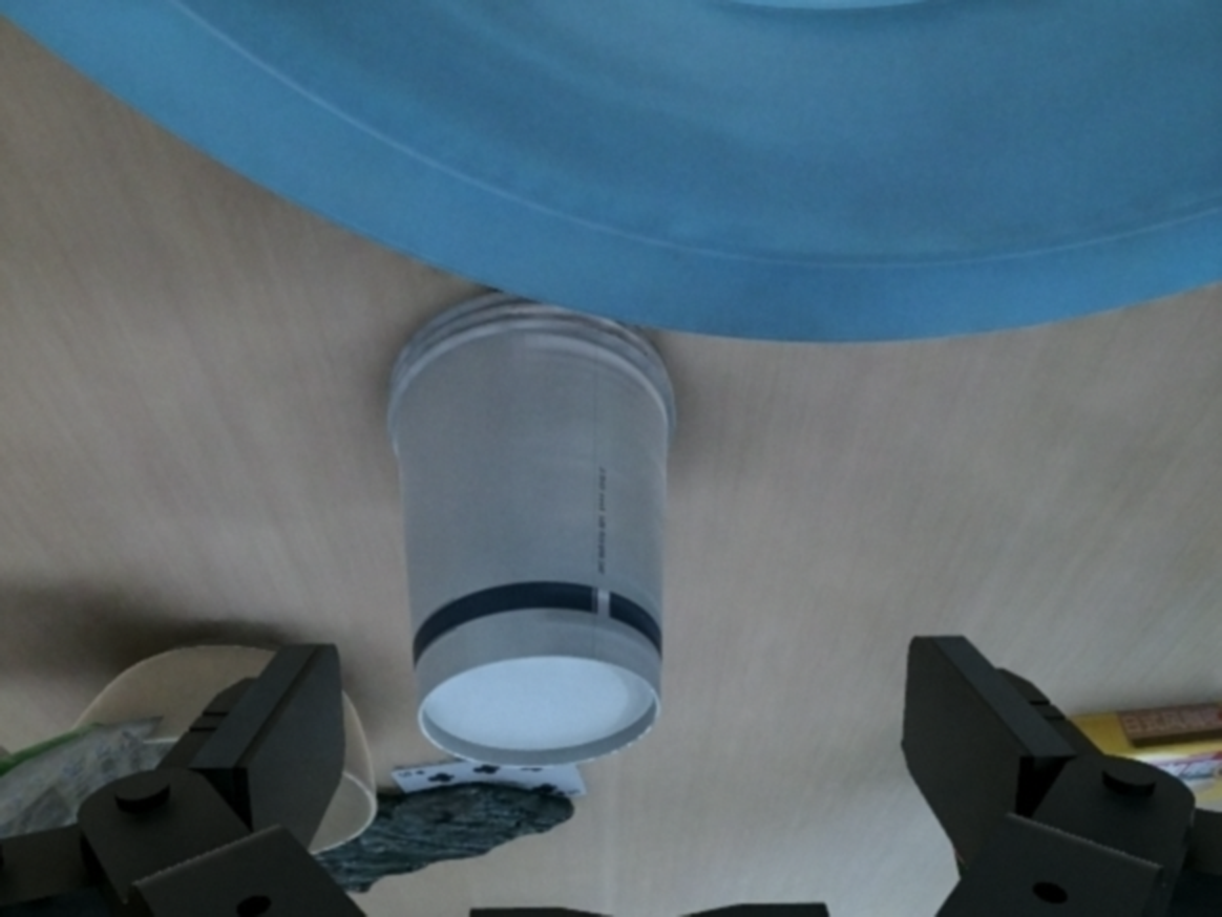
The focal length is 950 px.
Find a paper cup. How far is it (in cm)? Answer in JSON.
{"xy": [541, 610], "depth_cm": 19.4}
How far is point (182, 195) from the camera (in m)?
0.217
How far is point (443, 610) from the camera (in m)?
0.202
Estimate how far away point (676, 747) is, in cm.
45.9
